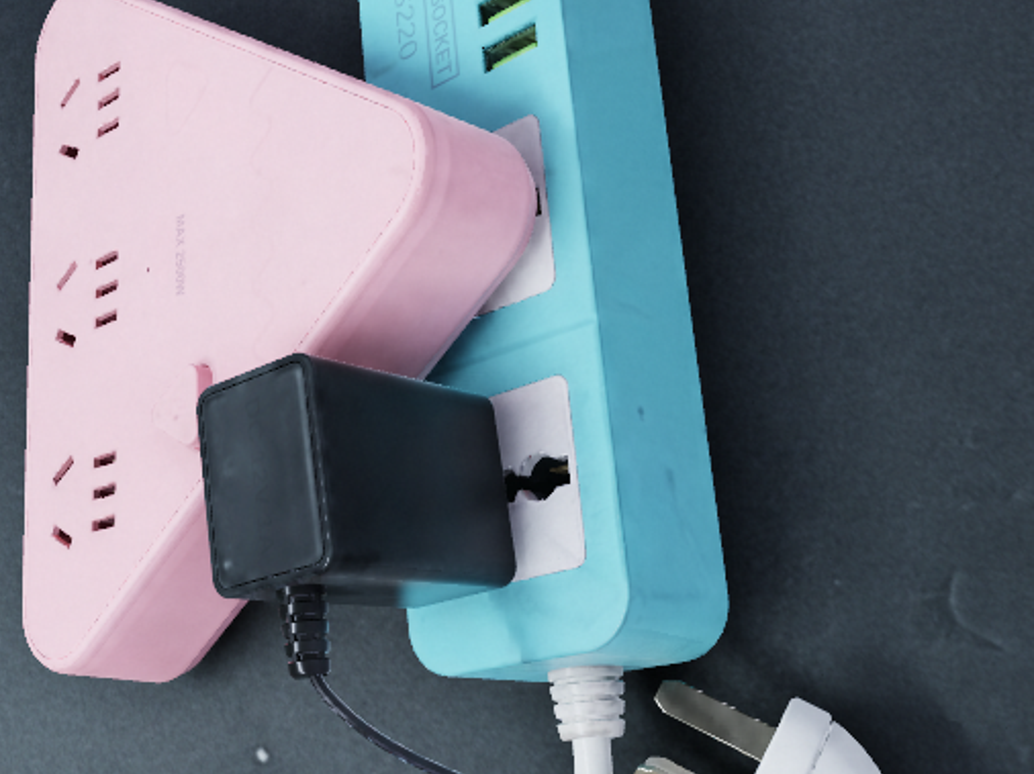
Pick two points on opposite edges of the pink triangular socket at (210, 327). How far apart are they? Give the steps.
Actual size ≈ 12.4 cm
Endpoints: (75, 674), (313, 63)
Size in the image = √((313 - 75)² + (674 - 63)²) = 656 px
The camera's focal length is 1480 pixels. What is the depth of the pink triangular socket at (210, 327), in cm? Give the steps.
Distance from the camera = focal length · actual size / size in the image = 1480 · 12.4 / 656 = 28.0 cm
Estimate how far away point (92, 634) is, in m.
0.285
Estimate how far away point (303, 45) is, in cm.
34.0
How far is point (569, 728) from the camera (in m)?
0.261
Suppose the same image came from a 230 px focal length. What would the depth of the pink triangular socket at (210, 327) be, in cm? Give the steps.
Distance from the camera = focal length · actual size / size in the image = 230 · 12.4 / 656 = 4.3 cm
